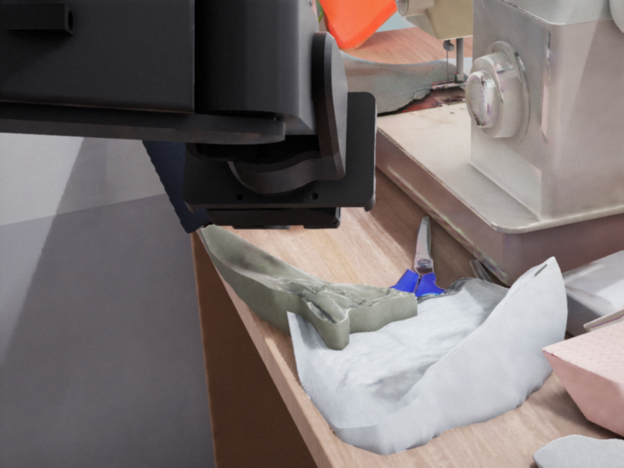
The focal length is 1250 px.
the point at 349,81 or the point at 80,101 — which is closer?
the point at 80,101

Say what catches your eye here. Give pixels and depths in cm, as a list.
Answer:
- olive green garment [276,283]: 92.1 cm

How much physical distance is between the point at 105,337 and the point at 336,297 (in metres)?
0.909

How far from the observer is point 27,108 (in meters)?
0.475

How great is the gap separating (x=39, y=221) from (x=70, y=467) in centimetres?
38.8

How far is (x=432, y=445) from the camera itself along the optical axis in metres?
0.779

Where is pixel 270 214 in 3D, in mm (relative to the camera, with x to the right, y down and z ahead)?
(-23, -10, 676)

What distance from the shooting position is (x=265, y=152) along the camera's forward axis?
2.030 feet

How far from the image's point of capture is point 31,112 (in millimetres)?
476

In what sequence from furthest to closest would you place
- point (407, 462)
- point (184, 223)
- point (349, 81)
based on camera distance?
point (349, 81) → point (184, 223) → point (407, 462)

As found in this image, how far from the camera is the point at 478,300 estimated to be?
0.912 m

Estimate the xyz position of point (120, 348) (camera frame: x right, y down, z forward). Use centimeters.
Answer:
(-26.9, 16.1, 175.8)

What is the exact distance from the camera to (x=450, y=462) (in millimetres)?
762

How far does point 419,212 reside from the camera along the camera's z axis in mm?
1100

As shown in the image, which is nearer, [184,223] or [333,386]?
[333,386]

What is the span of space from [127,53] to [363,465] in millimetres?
365

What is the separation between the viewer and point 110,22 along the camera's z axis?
0.484 meters

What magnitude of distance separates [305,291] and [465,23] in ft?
1.208
